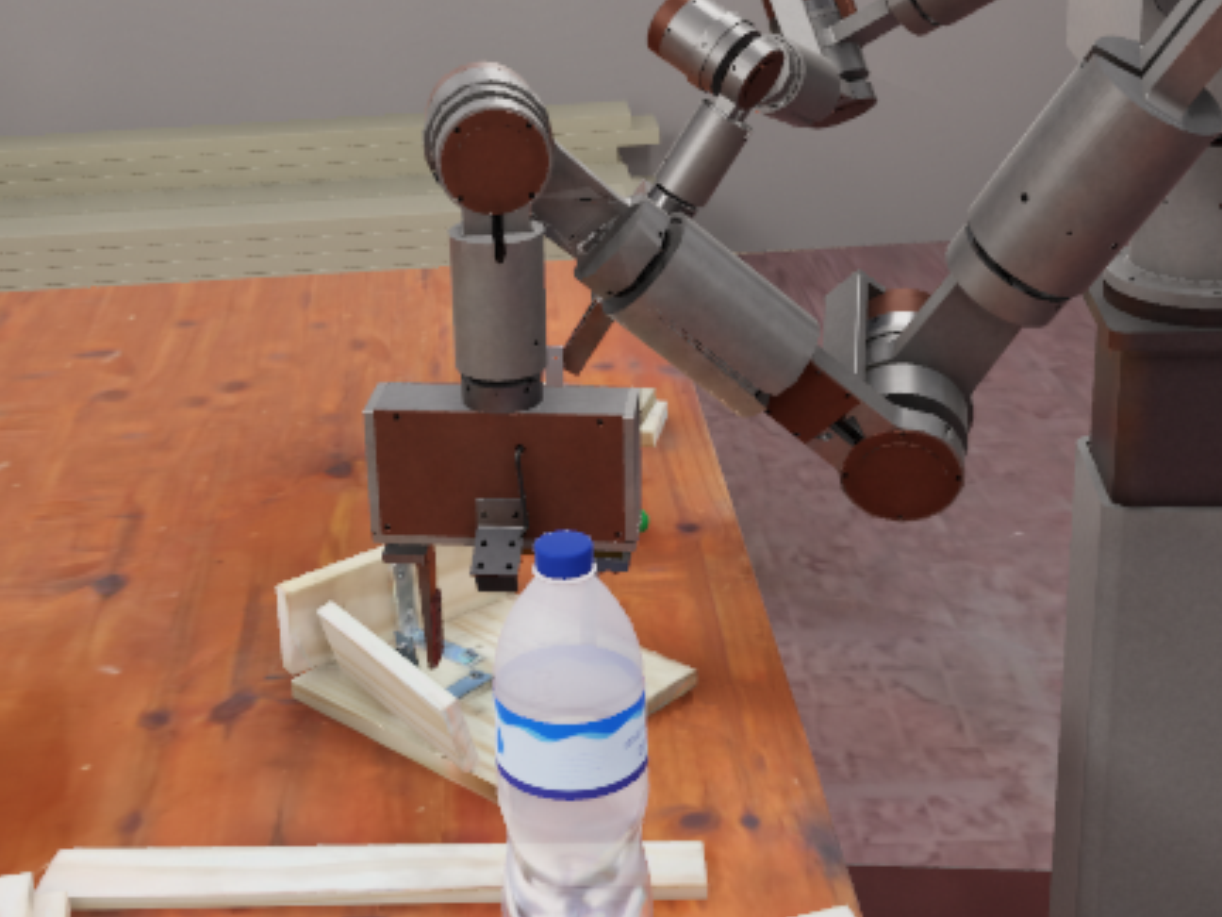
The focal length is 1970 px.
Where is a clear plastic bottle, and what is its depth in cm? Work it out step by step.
Location: (547, 774)
Edge pixels: (495, 775), (647, 768)
Size in pixels = √((647 − 495)² + (775 − 768)²) = 152 px
Physical size ≈ 7.9 cm
Distance from the camera = focal length × physical size ÷ size in pixels = 1970 × 7.9 ÷ 152 = 102.4 cm
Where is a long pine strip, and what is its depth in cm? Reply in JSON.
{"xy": [343, 873], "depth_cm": 118.1}
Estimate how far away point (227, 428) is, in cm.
186.8
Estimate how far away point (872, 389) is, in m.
1.159
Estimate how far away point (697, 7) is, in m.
1.684
